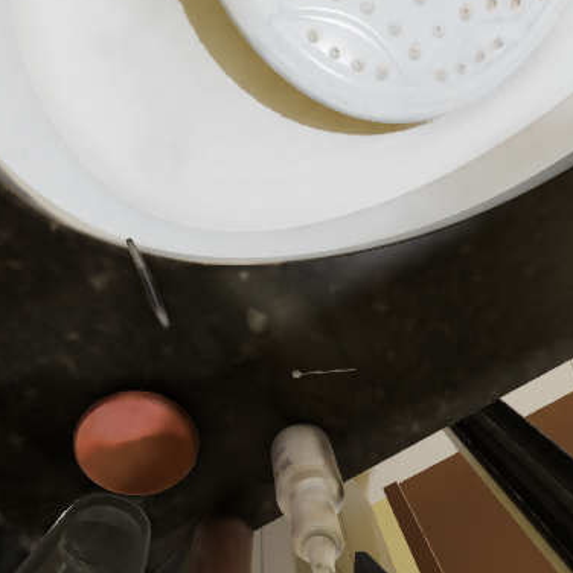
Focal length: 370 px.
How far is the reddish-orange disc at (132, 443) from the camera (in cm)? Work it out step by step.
Actual size ≈ 5.7 cm
Edge pixels: (73, 443), (197, 443)
Size in pixels = 197 - 73 = 124 px
Depth = focal length · actual size / size in pixels = 370 · 5.7 / 124 = 17.0 cm
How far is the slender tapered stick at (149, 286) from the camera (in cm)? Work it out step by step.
Actual size ≈ 4.0 cm
Edge pixels: (130, 237), (166, 327)
Size in pixels = √((166 - 130)² + (327 - 237)²) = 97 px
Depth = focal length · actual size / size in pixels = 370 · 4.0 / 97 = 15.3 cm
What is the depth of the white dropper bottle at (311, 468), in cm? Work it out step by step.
Actual size ≈ 2.8 cm
Edge pixels: (274, 475), (336, 465)
Size in pixels = √((336 - 274)² + (475 - 465)²) = 63 px
Depth = focal length · actual size / size in pixels = 370 · 2.8 / 63 = 16.4 cm
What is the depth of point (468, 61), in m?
0.171
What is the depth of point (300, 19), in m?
0.152
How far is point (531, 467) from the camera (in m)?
0.505
